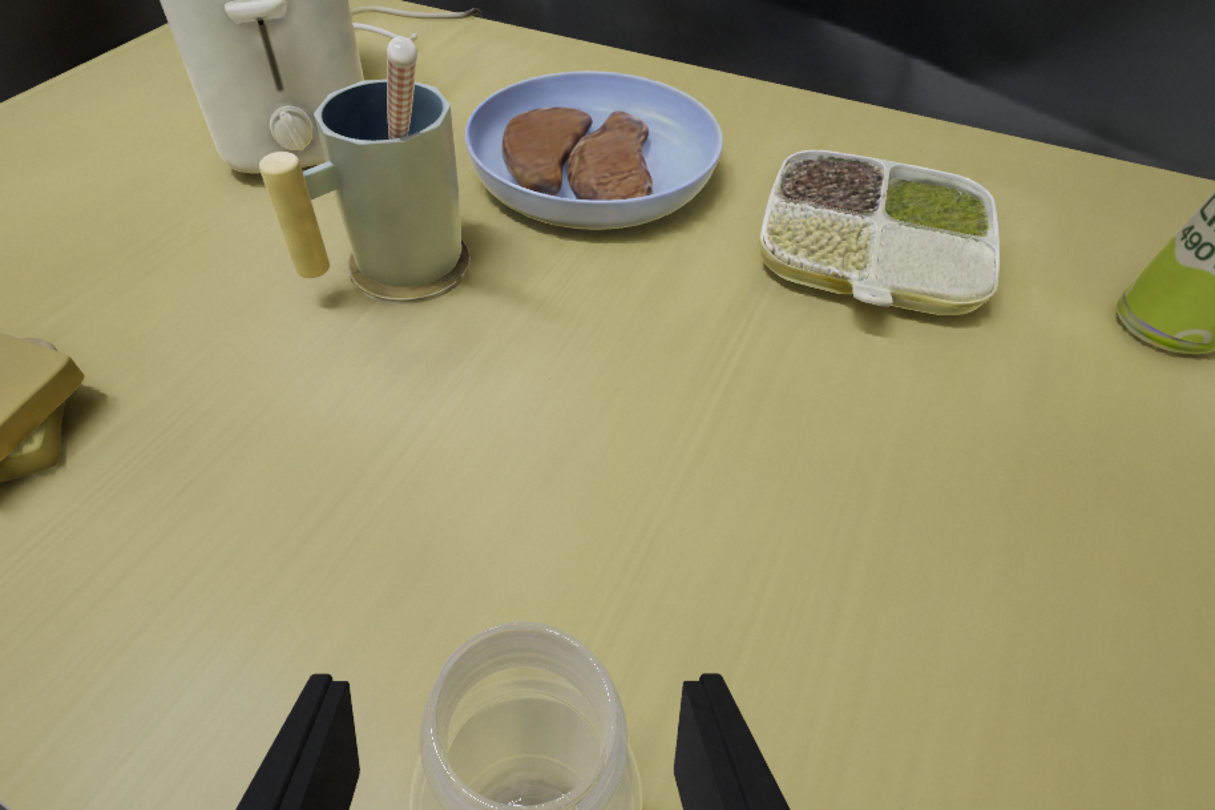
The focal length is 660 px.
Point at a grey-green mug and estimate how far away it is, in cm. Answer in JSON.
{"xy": [386, 182], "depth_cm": 40.4}
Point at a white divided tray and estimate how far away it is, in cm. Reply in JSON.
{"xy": [921, 228], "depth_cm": 48.3}
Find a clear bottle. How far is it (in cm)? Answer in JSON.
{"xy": [544, 788], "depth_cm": 25.1}
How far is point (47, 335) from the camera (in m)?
0.45
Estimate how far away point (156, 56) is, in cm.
70.4
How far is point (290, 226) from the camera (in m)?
0.41
